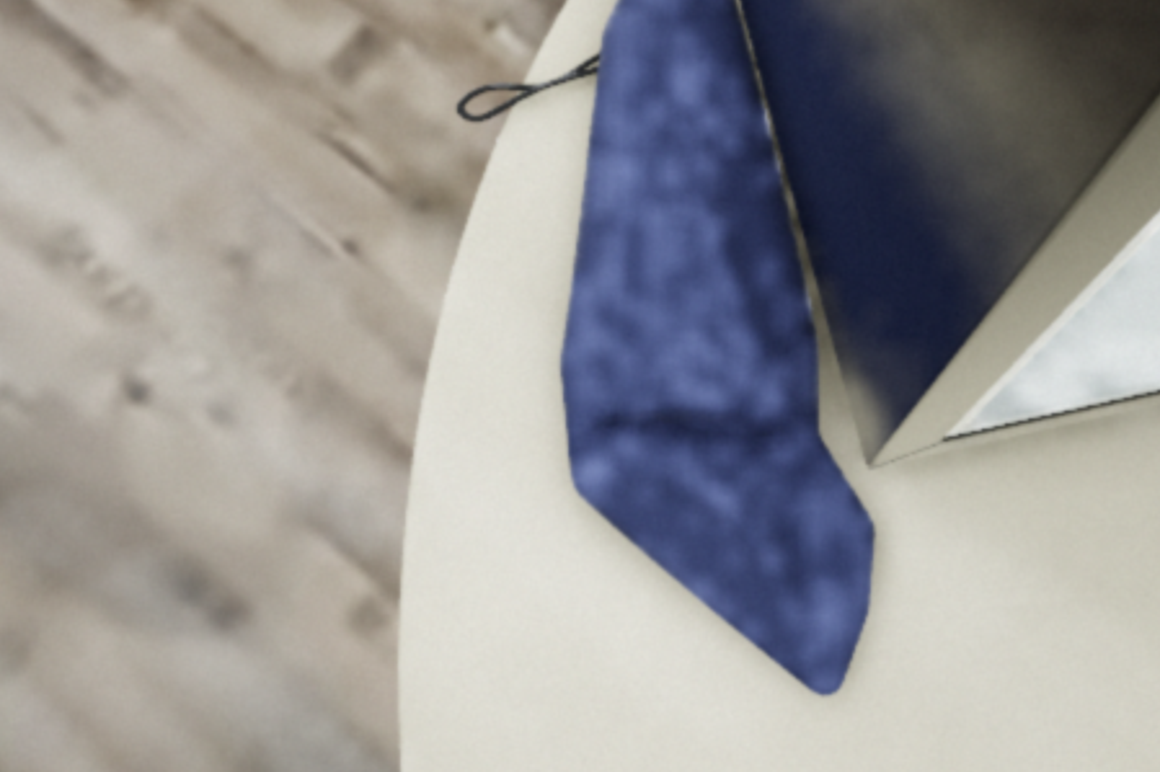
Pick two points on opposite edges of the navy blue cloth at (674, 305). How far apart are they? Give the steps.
Real size ≈ 8.5 cm
Edges: (563, 336), (803, 270)
Apparent size = √((803 - 563)² + (336 - 270)²) = 249 px
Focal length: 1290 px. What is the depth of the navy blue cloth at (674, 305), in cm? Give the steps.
Depth = focal length × real size / apparent size = 1290 × 8.5 / 249 = 44.0 cm
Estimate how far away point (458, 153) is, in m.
1.276
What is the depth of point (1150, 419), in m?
0.450
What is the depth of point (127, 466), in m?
1.141
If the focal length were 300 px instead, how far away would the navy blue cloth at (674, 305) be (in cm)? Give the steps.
Depth = focal length × real size / apparent size = 300 × 8.5 / 249 = 10.2 cm
